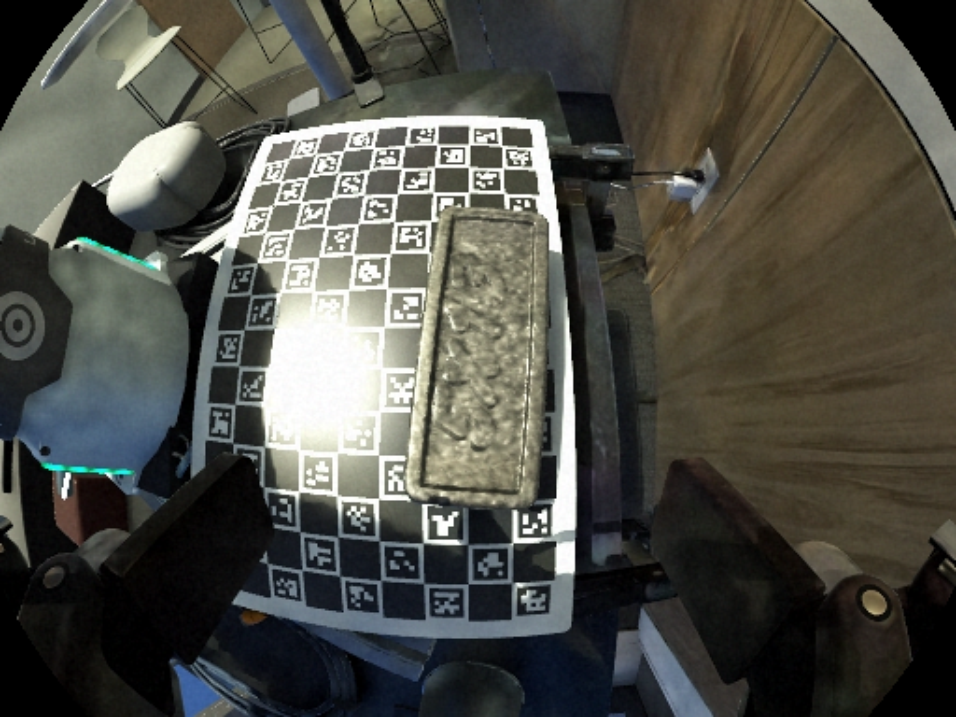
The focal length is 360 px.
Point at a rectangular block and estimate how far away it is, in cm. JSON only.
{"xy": [501, 366], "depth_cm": 13.9}
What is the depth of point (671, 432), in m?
0.824
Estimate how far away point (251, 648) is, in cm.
19.9
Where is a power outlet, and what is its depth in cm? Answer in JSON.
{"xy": [712, 180], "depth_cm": 54.2}
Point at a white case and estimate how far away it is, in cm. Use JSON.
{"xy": [163, 174], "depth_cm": 21.8}
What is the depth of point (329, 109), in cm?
30.6
